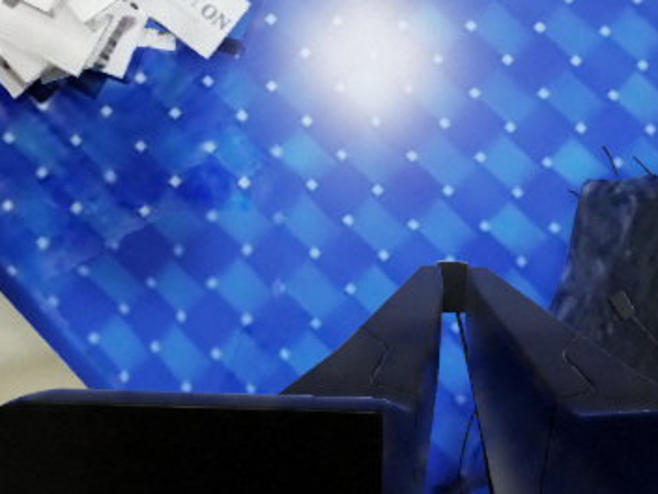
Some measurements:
**Question:** Who's closer to the camera, the point at x=586, y=365 or the point at x=643, y=315?
**Answer:** The point at x=586, y=365.

**Question:** Estimate how far the point at x=649, y=229 lies from the point at x=167, y=440 in the physical scene.
**Answer:** 0.230 m.

**Question:** Need the closer of the point at x=167, y=440 and the point at x=492, y=319 to the camera.
**Answer:** The point at x=167, y=440.

